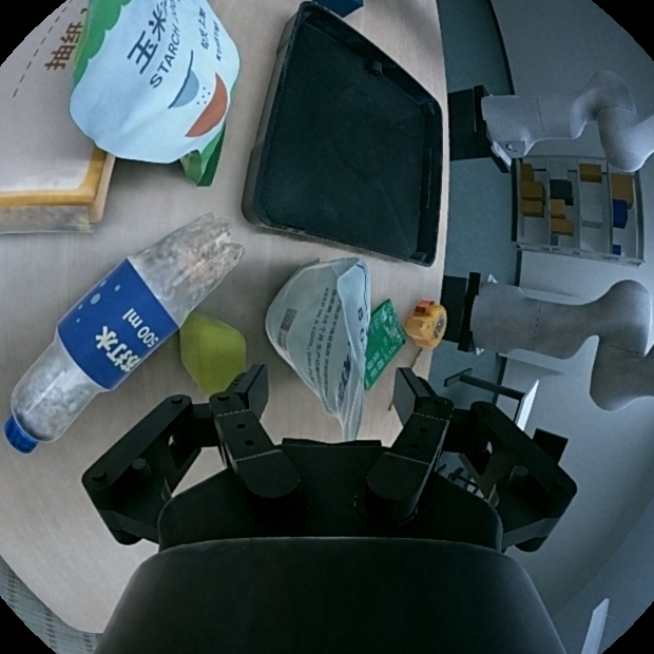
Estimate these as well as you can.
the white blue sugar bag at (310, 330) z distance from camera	20.9 cm
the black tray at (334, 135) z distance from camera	27.4 cm
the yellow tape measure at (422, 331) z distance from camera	39.7 cm
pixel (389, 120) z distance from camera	32.1 cm
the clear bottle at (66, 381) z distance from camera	12.4 cm
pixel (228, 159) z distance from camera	21.4 cm
